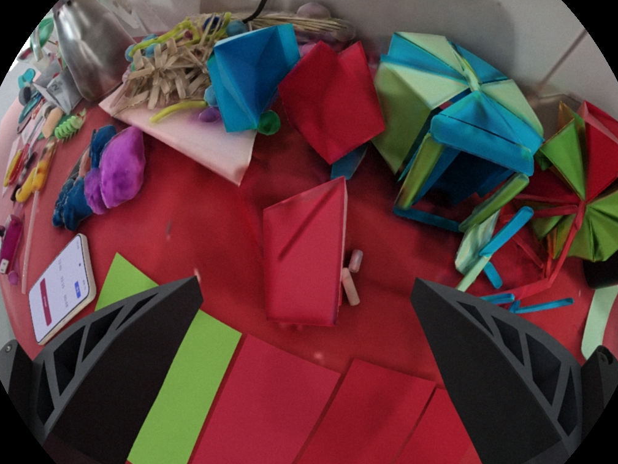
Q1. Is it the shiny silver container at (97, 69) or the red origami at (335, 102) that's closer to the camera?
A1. red origami

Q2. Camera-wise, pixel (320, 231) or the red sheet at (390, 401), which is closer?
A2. pixel (320, 231)

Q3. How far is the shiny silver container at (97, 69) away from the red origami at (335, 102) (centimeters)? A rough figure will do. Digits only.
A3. 43

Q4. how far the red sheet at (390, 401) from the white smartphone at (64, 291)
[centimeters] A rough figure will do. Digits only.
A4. 34

